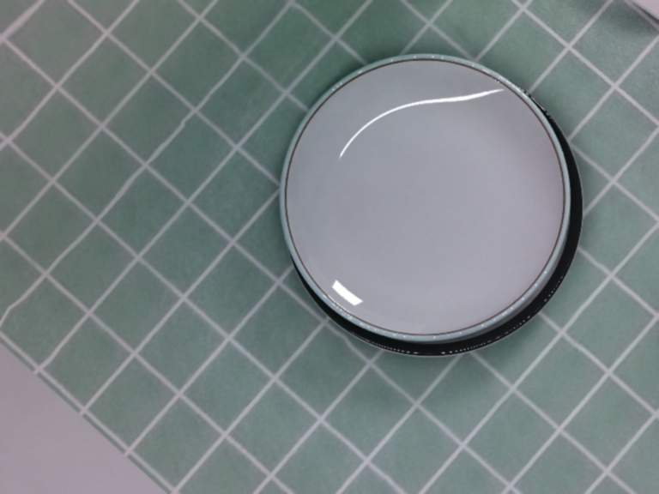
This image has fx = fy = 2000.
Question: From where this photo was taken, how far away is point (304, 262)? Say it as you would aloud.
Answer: one hundred twenty-four centimetres

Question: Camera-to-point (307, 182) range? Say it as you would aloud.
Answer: one hundred twenty-five centimetres

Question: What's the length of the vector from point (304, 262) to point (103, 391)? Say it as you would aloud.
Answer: fifteen centimetres

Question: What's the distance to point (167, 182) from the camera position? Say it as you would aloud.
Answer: one hundred twenty-eight centimetres

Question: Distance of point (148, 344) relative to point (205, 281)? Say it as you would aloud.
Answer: five centimetres

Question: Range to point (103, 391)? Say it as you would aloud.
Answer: one hundred twenty-seven centimetres

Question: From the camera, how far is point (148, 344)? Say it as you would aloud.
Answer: one hundred twenty-seven centimetres

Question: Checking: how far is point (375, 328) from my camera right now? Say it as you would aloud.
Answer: one hundred twenty-three centimetres

